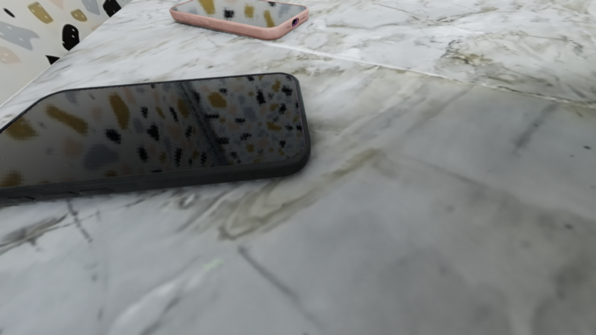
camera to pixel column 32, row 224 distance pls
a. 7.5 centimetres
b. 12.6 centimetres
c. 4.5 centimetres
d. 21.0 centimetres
a. 7.5 centimetres
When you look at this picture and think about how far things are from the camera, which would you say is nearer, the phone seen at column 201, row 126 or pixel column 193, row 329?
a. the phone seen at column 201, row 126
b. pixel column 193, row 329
b. pixel column 193, row 329
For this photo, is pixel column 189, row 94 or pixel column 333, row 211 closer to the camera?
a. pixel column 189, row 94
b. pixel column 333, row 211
b. pixel column 333, row 211
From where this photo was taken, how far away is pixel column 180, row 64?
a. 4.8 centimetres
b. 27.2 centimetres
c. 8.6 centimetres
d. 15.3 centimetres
d. 15.3 centimetres
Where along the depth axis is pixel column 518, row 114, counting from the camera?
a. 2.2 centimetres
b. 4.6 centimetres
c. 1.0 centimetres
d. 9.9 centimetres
d. 9.9 centimetres
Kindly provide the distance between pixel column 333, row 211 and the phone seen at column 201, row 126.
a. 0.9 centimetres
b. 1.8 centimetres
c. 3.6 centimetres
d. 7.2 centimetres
d. 7.2 centimetres
